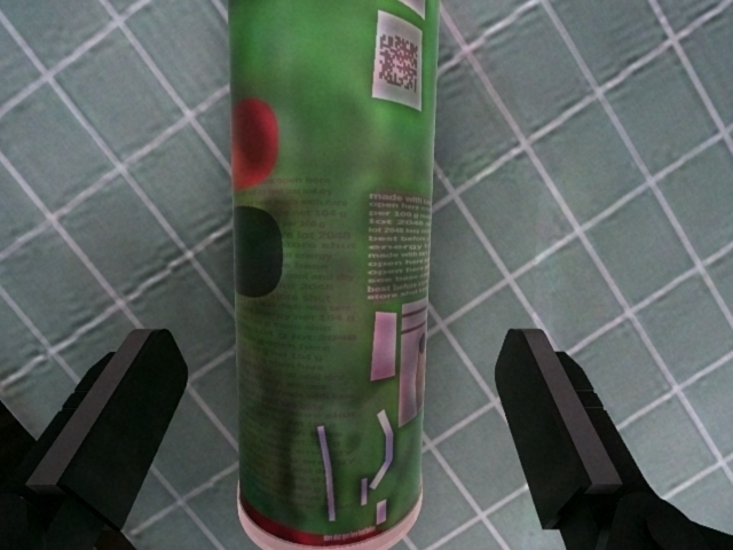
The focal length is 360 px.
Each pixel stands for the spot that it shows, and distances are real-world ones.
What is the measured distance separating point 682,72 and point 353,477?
214 mm

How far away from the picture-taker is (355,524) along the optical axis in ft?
0.356

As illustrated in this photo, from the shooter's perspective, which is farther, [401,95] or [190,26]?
[190,26]

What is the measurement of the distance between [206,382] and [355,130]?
14.0 centimetres

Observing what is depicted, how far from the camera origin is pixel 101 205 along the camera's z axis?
0.532 feet

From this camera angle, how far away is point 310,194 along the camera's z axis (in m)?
0.096

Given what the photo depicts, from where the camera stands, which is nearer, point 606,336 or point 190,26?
point 190,26

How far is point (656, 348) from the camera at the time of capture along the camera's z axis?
0.175 m

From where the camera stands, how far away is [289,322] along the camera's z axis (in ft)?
0.331

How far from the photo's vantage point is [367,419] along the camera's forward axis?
106mm

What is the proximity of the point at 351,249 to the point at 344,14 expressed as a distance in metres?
0.059

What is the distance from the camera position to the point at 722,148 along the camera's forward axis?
164mm

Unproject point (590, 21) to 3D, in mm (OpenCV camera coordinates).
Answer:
(97, -110, 157)

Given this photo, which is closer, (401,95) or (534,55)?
(401,95)

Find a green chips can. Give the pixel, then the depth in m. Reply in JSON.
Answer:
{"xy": [360, 71], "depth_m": 0.093}

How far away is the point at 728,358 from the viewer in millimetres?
177

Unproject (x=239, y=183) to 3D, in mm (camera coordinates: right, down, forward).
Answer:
(-37, -27, 107)

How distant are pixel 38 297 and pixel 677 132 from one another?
301 mm
